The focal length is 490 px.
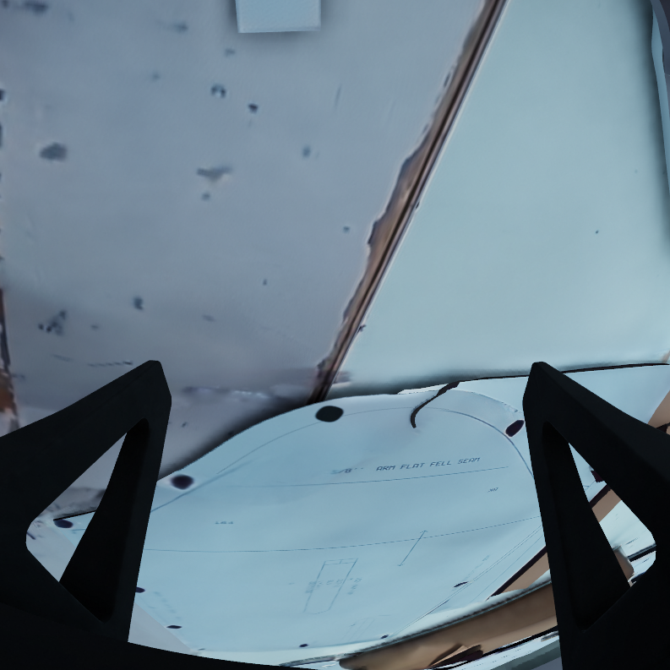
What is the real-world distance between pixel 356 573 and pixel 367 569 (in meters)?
0.012

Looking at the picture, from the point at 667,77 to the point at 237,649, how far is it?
2.692 feet

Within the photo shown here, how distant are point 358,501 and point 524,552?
0.292 metres

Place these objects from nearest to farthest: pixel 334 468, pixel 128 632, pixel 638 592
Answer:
pixel 638 592 → pixel 128 632 → pixel 334 468

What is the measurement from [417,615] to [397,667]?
0.674 feet

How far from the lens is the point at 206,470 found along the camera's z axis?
0.283 metres

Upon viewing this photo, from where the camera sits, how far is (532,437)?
110mm

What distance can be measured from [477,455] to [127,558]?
267 millimetres

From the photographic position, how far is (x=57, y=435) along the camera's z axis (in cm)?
7.4

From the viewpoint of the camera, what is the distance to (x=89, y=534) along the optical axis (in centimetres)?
9.5

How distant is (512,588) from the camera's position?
2.054ft

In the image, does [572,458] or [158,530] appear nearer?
[572,458]

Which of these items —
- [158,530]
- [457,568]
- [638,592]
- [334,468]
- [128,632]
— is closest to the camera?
[638,592]

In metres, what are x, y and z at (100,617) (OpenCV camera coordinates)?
(-0.049, 0.061, 0.085)

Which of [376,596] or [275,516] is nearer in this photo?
[275,516]

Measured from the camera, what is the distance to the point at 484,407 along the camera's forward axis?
0.920 ft

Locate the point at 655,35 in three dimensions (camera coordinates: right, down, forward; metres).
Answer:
(0.128, -0.115, 0.139)

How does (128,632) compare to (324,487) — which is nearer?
(128,632)

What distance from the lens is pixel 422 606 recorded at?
582mm

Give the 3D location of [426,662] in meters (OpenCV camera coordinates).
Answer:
(0.149, 0.575, 0.716)

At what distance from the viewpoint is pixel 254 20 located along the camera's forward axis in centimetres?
12.8

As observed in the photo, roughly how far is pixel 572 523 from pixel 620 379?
246mm

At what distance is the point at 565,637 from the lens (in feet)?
0.277
